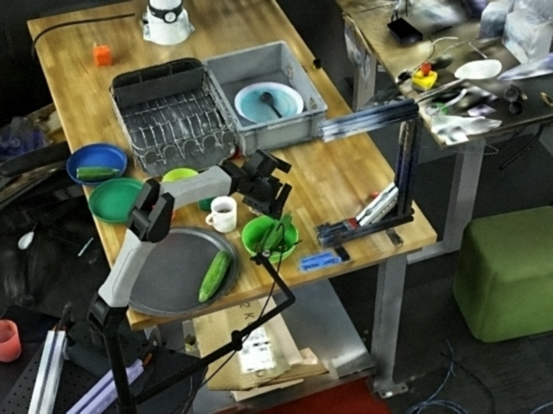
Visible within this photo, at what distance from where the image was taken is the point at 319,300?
11.257ft

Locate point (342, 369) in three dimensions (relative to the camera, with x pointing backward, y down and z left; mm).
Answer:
(-3222, 538, -218)

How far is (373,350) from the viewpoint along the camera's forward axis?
3199mm

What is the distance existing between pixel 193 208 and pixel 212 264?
0.270 m

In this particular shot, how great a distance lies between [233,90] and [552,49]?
1144mm

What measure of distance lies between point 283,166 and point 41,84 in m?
1.699

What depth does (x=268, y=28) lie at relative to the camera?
3.564 m

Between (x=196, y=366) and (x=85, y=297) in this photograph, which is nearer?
(x=196, y=366)

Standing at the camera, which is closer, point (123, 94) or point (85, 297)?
point (123, 94)

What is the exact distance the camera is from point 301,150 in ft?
10.129

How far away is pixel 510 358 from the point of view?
11.261 feet

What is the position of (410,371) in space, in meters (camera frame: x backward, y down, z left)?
(-3.398, 0.574, -0.468)

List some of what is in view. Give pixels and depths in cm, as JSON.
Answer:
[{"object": "grey dish rack", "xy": [151, 156], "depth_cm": 290.7}, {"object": "blue plate", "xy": [90, 152], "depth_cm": 308.8}, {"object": "dish rack cutlery box", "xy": [150, 78], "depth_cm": 317.7}]

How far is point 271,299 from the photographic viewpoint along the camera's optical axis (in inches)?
129.40

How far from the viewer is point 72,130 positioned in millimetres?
3169

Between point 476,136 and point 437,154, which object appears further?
point 437,154

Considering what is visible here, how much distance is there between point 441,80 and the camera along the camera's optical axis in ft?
10.852

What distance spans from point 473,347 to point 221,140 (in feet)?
3.900
